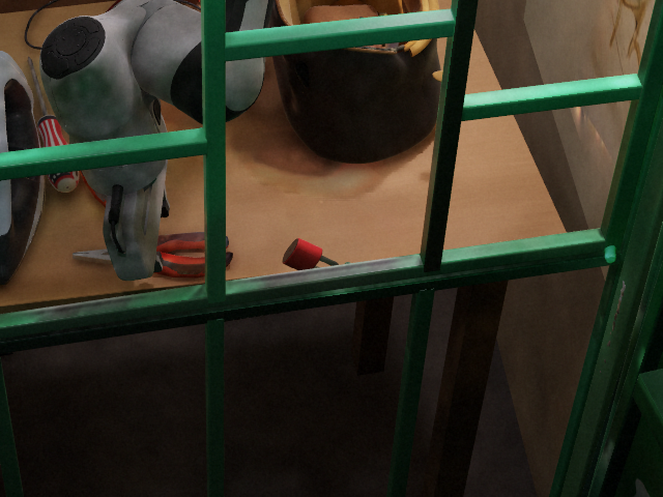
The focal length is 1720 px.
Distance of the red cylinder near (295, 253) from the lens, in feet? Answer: 5.9
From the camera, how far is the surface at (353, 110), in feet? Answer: 6.4
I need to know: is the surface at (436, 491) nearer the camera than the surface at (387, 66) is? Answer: no
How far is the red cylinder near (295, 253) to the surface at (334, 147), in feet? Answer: 0.8
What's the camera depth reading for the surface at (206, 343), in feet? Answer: 5.9
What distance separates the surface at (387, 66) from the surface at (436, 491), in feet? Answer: 2.4
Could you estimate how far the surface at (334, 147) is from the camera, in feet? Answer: 6.5
